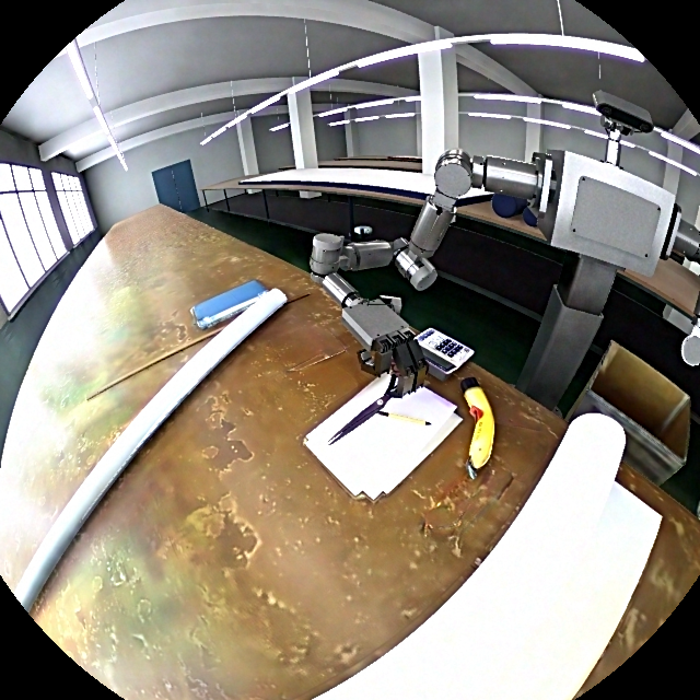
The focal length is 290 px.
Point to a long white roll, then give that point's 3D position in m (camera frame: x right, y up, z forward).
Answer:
[108,476], at (-0.582, -0.305, 0.470)

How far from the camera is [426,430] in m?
0.591

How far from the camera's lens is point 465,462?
0.526 m

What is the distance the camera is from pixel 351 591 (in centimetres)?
35.7

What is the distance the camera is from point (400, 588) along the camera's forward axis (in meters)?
0.353

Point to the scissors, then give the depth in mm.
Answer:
[368,415], 567 mm

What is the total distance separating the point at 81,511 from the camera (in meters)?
0.384

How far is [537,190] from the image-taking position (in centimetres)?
46.4

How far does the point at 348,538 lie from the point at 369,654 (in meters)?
0.223

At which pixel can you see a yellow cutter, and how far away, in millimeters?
(483,447), 500 millimeters

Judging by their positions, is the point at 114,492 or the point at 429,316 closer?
the point at 114,492

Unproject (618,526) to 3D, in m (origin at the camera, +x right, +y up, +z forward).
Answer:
(0.563, -0.370, 0.325)

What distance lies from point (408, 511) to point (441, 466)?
11.7 cm

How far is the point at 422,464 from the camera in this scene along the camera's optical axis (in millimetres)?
536

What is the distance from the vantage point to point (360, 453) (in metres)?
0.563

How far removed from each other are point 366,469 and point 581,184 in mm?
750

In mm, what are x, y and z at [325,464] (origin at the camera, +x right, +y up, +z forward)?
(-50, -233, 551)

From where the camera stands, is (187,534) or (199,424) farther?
(199,424)

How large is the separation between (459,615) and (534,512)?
0.635 feet

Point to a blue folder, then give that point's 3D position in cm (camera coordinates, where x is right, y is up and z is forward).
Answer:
(246,298), at (-41.1, 20.6, 107.7)

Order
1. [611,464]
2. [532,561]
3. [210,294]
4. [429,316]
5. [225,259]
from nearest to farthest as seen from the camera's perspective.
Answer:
[532,561] < [611,464] < [210,294] < [225,259] < [429,316]
